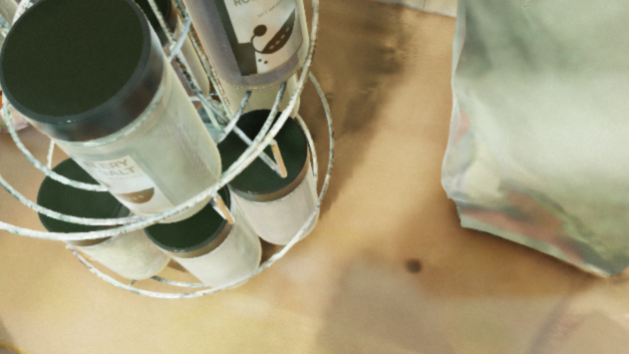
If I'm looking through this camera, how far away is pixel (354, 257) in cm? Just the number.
38.4
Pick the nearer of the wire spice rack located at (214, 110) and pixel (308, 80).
wire spice rack located at (214, 110)
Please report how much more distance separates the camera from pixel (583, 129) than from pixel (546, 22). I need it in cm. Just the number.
5.2
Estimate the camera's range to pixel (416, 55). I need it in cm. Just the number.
43.2
